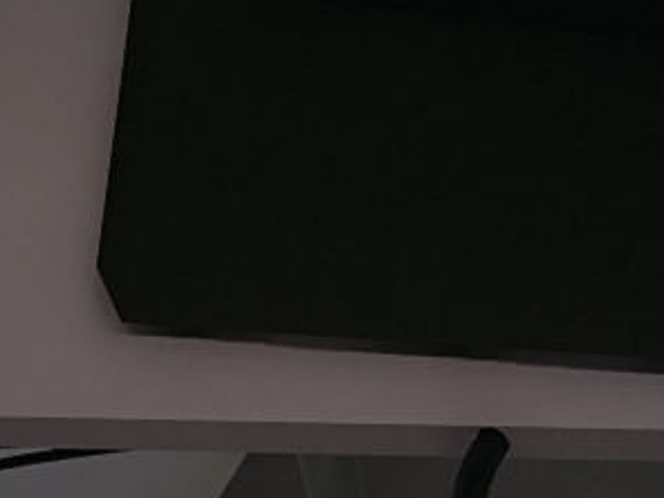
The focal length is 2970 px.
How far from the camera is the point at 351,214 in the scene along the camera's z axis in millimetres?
611

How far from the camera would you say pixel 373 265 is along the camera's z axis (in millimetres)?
606

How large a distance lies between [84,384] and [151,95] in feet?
0.21

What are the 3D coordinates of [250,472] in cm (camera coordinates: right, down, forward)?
(-3.9, 10.5, 140.4)

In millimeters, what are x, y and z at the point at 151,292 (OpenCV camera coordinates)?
(-37, 9, 608)

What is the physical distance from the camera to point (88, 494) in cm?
121.0

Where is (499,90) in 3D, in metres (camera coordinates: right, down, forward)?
(0.035, -0.033, 0.619)

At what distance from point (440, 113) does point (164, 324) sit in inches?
2.85

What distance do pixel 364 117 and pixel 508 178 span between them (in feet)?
0.11

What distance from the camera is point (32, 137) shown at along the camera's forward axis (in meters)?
0.63

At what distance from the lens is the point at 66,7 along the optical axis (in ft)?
2.12

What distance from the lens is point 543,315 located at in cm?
59.8

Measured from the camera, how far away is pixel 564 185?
0.61 meters

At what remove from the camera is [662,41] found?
61.9cm

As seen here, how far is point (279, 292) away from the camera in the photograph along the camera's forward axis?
0.60 meters
